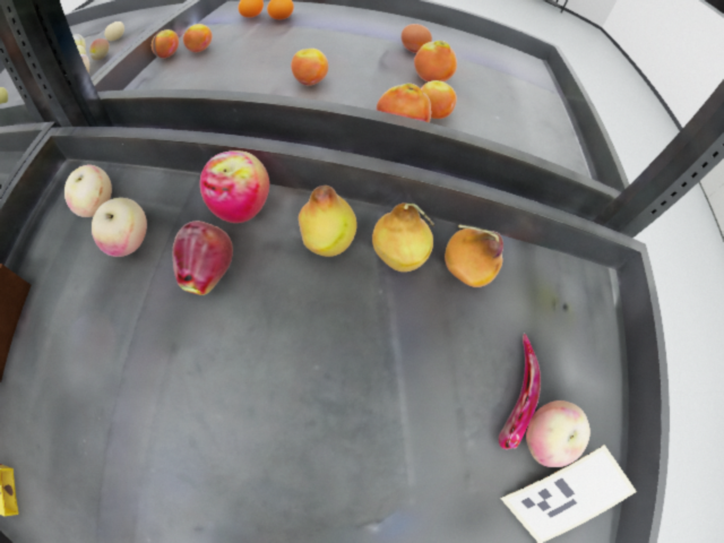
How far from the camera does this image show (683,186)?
31.9 cm

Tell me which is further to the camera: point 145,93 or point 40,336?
point 145,93

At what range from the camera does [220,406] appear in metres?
0.340

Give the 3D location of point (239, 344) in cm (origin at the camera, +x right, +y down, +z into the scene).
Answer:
(-14.7, 8.7, 37.6)

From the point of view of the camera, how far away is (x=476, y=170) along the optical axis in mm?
523

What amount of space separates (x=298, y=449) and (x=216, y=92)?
0.551 meters

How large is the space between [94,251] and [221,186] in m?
0.253

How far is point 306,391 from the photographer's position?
362mm

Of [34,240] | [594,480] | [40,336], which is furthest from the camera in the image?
[34,240]

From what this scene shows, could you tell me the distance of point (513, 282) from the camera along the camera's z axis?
458 mm

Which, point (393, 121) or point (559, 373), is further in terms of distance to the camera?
point (393, 121)

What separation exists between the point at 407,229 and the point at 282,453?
0.961 ft

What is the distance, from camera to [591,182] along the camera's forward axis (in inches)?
19.22

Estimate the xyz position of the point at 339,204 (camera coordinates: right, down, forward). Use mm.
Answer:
(-26, -80, 393)

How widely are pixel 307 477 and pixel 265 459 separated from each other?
0.167 ft

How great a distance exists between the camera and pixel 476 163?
20.04 inches

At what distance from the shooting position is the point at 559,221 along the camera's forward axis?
1.416ft
